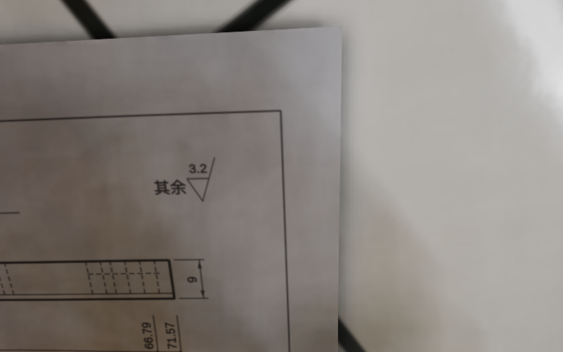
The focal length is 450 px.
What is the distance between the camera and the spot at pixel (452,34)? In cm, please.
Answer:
7.5 centimetres
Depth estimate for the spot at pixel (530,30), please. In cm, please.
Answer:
7.4 centimetres
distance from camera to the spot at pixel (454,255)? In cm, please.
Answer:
8.9 centimetres
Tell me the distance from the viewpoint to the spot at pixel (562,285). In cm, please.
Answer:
9.0 centimetres
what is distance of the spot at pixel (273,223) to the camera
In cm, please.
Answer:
8.3 centimetres
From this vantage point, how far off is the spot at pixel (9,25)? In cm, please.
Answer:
7.5 centimetres
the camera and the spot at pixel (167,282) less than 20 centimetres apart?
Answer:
Yes
